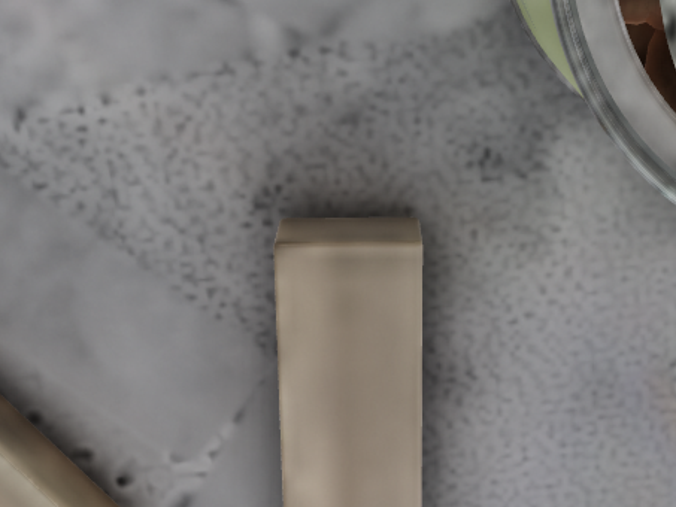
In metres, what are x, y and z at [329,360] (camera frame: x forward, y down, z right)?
(0.199, 0.018, -0.001)

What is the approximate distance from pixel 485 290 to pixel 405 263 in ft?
0.080

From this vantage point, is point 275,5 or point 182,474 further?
point 182,474

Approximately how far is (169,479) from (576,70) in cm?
12.8

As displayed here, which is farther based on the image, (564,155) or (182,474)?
(182,474)

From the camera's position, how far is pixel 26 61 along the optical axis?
199mm

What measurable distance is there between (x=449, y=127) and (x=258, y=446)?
0.236 ft

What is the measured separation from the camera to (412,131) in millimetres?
201

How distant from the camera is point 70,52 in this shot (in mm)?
198

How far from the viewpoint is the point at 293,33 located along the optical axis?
0.196 metres

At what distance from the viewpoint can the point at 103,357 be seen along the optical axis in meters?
0.217

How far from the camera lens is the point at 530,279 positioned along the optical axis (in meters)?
0.210

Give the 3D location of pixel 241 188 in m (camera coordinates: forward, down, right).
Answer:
(0.206, -0.012, -0.017)

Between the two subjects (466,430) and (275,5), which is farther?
(466,430)

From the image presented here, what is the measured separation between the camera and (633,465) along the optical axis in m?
0.222

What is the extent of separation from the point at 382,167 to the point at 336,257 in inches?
0.81

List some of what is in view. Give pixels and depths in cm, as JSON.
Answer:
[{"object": "wooden block", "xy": [375, 287], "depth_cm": 19.5}]

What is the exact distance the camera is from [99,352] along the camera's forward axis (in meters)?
0.217
